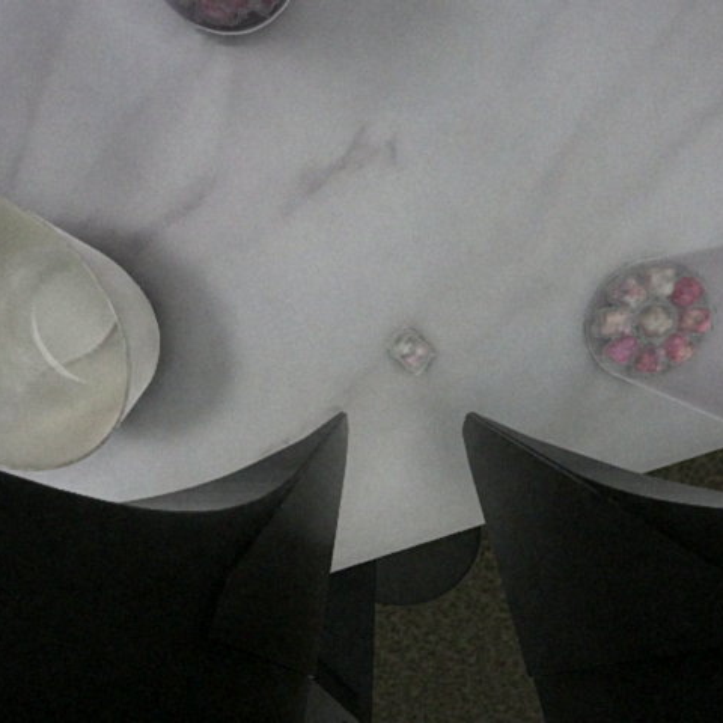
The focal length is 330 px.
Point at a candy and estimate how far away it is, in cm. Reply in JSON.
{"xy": [410, 341], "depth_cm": 17.6}
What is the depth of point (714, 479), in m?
1.061
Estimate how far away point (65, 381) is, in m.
0.189
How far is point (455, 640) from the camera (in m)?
1.209
